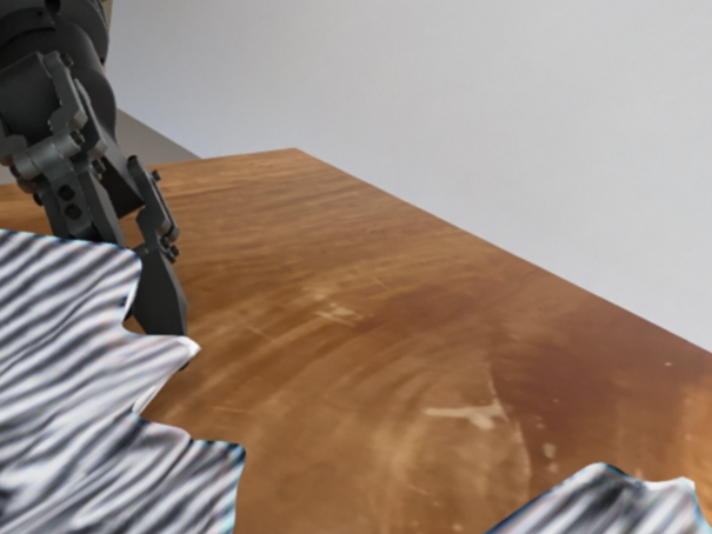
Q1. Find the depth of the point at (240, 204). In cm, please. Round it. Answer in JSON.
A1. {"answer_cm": 57}

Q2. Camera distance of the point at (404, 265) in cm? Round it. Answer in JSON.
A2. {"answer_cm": 54}

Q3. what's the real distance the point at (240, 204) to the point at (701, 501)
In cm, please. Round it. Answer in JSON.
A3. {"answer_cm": 35}

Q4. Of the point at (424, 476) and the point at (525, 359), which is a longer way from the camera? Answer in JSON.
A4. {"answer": "point at (525, 359)"}

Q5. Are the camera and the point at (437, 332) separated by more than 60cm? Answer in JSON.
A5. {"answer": false}

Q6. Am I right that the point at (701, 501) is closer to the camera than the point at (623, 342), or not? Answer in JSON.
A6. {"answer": true}

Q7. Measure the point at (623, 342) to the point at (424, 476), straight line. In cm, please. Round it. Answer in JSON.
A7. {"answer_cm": 23}

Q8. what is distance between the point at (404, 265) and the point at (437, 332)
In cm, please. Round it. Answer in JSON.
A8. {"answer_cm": 9}

